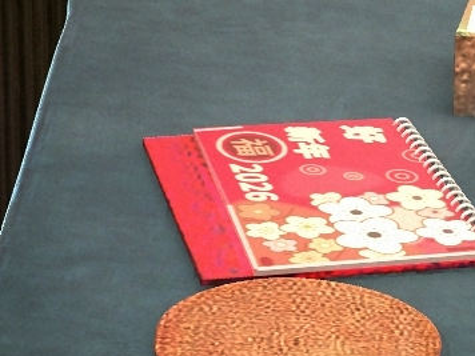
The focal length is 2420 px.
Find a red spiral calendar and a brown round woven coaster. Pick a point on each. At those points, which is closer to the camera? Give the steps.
Red spiral calendar: pixel (259, 187), depth ≈ 149.1 cm
Brown round woven coaster: pixel (315, 354), depth ≈ 130.3 cm
Depths: 130.3 < 149.1
Closer: brown round woven coaster
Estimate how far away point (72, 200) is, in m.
1.485
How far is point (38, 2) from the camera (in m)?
2.152
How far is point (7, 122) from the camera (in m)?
2.099
